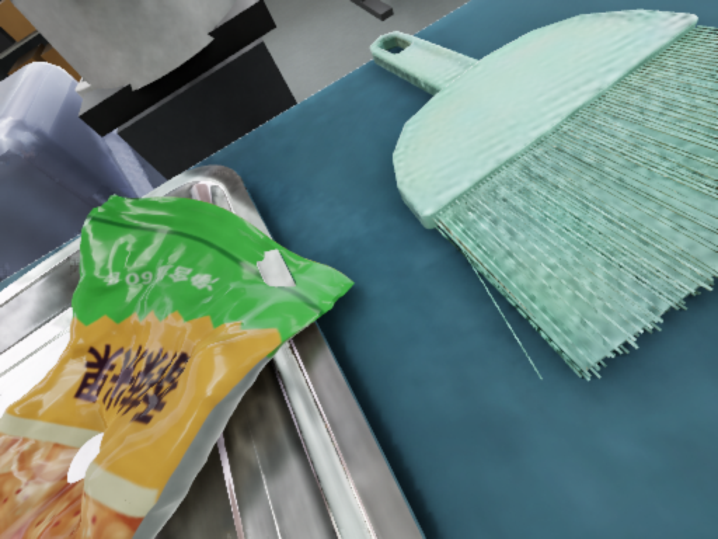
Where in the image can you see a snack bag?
(154,268)

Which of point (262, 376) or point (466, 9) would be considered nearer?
point (262, 376)

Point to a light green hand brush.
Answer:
(567,195)

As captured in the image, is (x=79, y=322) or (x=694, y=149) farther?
(x=79, y=322)

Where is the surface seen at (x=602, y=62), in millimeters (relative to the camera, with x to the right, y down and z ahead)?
(85, -72, 121)

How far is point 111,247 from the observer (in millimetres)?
129

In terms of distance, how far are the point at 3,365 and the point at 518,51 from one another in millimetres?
266

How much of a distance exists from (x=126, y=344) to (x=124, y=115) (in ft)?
0.80

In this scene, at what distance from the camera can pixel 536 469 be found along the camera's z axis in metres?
0.08

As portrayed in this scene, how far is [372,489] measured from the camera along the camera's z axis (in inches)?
2.94

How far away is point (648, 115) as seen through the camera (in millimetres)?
107

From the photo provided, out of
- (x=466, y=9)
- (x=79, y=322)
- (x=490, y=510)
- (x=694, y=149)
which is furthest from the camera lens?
(x=466, y=9)

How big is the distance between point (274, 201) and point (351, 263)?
0.190 feet

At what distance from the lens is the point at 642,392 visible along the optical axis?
7.8cm

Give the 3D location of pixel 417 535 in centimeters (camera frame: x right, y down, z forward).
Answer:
(1.1, 5.2, 6.8)

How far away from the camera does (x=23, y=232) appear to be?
37.5 centimetres

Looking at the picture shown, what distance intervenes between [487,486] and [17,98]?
0.52 m

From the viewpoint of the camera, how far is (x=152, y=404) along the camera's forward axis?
92 millimetres

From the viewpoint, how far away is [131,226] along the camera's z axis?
0.434 feet
